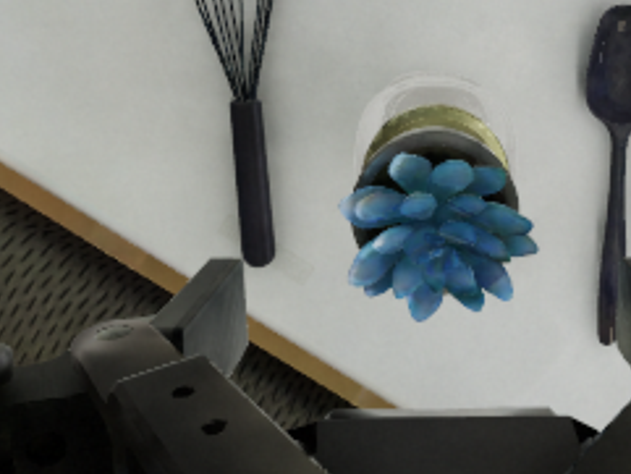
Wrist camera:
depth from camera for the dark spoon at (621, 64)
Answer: 375 mm or so.
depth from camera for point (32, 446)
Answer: 103 mm or so.
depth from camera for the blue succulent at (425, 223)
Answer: 201 mm or so.
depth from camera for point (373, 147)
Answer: 262 mm or so.
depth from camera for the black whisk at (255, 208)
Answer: 438 mm or so.
